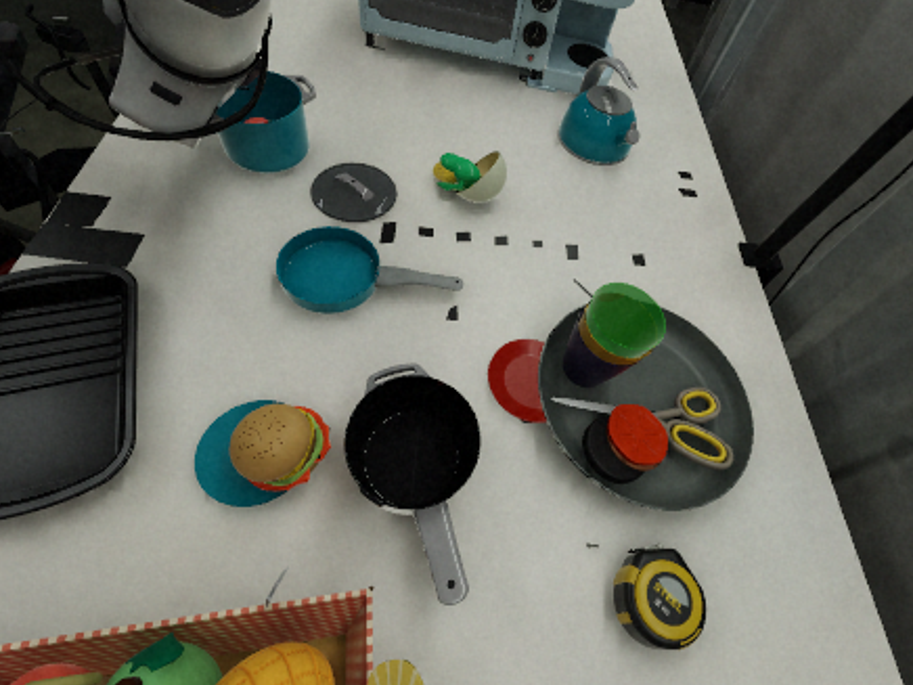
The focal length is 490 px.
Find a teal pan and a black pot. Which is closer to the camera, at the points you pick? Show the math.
Teal pan: pixel (336, 285), depth ≈ 57.8 cm
Black pot: pixel (419, 445), depth ≈ 48.7 cm
Depths: 48.7 < 57.8
Closer to the camera: black pot
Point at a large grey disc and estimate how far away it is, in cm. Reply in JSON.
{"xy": [641, 386], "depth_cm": 56.9}
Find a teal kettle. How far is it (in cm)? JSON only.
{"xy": [614, 133], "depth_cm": 74.7}
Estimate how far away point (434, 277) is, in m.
0.579
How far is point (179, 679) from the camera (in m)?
0.282
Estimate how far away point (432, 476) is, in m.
0.477
